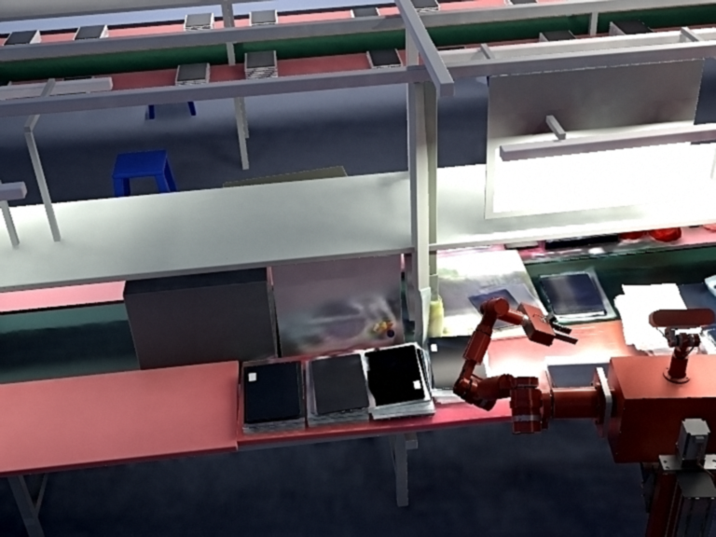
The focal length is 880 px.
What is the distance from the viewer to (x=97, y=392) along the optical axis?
306.7 centimetres

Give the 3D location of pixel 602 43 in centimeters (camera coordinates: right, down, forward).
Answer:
(93.1, -85.6, 335.9)

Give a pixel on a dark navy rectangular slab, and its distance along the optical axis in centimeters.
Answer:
(564, 289), 345.8 centimeters

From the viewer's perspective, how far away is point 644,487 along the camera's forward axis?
7.485 feet

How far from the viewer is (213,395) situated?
119.09 inches

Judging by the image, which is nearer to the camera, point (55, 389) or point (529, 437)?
point (55, 389)

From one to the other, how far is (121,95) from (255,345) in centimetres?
101.9

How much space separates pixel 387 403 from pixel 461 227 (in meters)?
0.663

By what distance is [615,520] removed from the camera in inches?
135.07

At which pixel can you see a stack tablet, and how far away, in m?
(387, 390), 2.902 m

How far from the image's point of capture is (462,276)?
11.643ft

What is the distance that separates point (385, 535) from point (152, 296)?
1.309 m

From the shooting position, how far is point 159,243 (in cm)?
306.2

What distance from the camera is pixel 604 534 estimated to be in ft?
11.081

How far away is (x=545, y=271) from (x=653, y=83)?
1.069 meters

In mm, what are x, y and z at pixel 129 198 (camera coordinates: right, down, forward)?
(-870, -268, 3358)

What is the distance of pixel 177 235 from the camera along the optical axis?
3.105 meters

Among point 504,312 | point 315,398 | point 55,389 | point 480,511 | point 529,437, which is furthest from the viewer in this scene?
point 529,437

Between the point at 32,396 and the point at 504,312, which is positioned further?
the point at 32,396
